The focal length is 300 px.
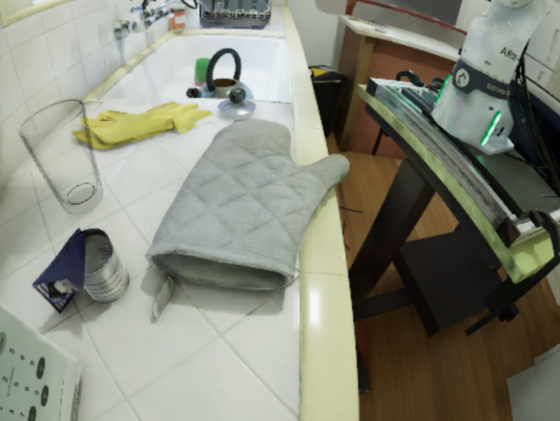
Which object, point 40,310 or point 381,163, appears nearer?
point 40,310

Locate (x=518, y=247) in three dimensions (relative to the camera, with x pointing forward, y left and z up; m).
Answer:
(0.386, -0.401, -0.052)

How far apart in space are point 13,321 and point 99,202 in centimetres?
26.4

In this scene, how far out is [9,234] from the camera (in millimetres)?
297

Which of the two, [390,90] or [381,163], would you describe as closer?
[390,90]

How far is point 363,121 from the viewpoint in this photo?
1.99 meters

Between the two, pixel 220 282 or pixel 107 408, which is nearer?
pixel 107 408

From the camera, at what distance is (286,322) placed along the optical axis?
274mm

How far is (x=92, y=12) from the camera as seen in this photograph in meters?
0.53

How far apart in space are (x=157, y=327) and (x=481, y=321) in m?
0.61

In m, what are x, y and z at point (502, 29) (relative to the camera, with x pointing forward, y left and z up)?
(0.346, -0.385, 0.315)

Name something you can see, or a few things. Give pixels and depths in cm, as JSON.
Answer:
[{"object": "small container", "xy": [61, 290], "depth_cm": 23.5}, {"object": "yellow rubber gloves", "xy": [172, 115], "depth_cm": 50.4}, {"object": "clear glass container", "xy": [73, 180], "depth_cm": 29.6}, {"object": "kettle lid", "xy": [235, 101], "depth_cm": 52.7}, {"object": "dish rack", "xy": [260, 1], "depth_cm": 106.2}, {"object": "grey oven mitt", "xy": [242, 192], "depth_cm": 32.8}]

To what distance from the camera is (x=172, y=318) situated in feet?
0.86

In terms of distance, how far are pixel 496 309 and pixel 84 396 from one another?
2.189 ft

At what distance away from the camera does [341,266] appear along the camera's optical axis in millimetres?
324

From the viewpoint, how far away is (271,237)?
0.925ft

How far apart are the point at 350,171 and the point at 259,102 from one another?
1.50m

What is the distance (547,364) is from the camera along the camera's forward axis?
0.81 meters
